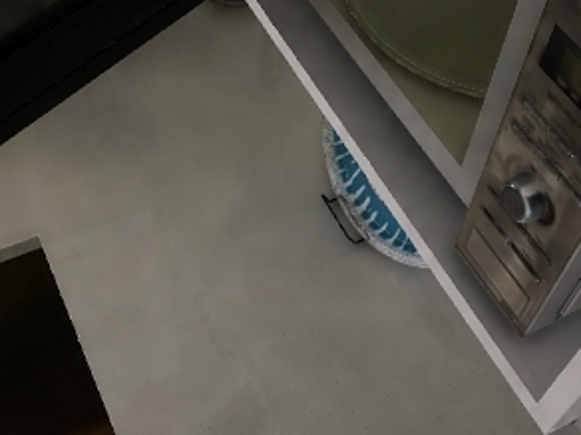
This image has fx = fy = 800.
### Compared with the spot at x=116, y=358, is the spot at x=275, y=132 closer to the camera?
no

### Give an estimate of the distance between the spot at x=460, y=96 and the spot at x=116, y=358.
roughly 671 mm

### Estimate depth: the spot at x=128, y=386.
roughly 1094 mm

